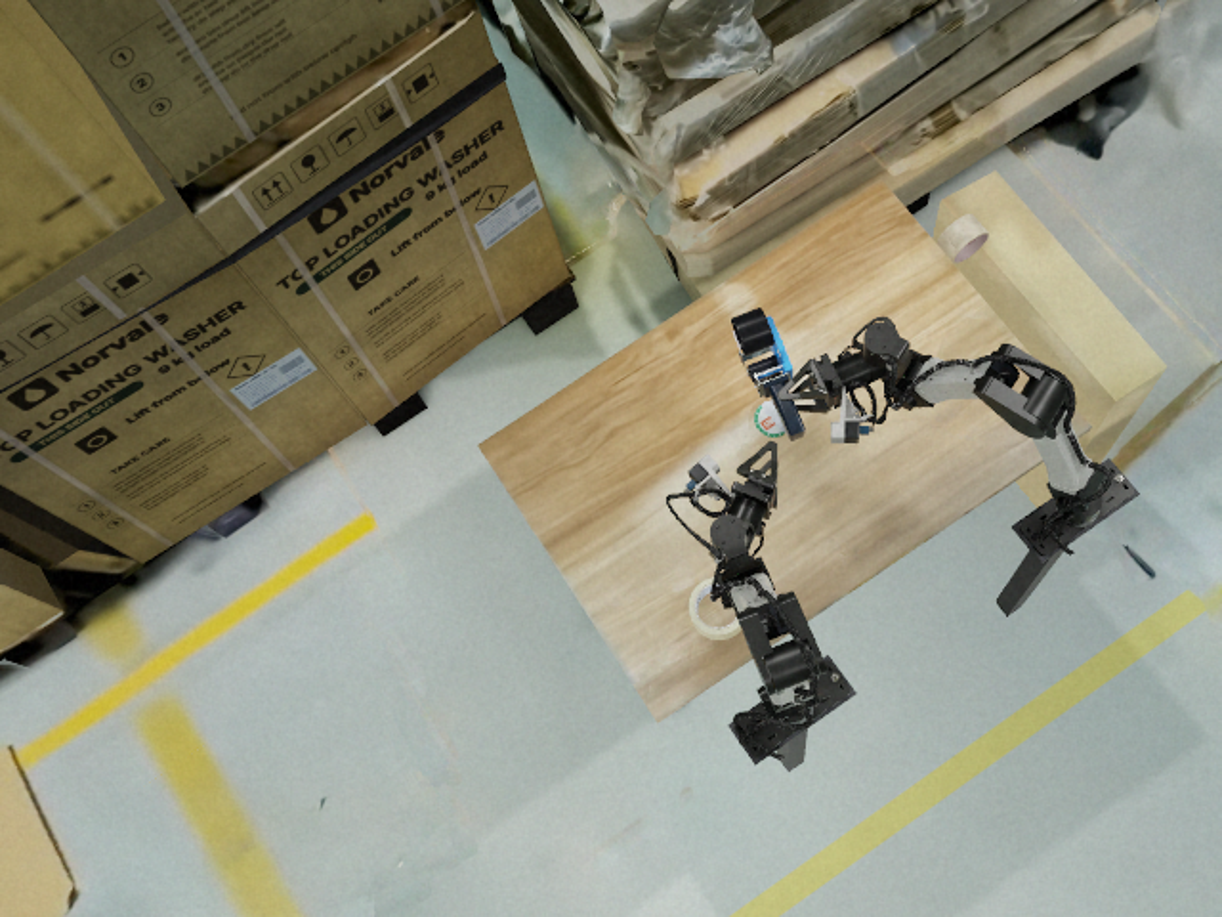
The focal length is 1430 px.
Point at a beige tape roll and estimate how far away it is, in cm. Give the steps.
Location: (959, 245)
Opposite edges: (945, 253), (980, 223)
Span in the image = √((980 - 945)² + (253 - 223)²) = 46 px
Physical span ≈ 8.1 cm
Distance = focal length × physical span / span in the image = 1430 × 8.1 / 46 = 251.8 cm
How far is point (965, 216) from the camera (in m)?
2.607
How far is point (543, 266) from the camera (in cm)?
330.0
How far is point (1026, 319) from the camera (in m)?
2.676
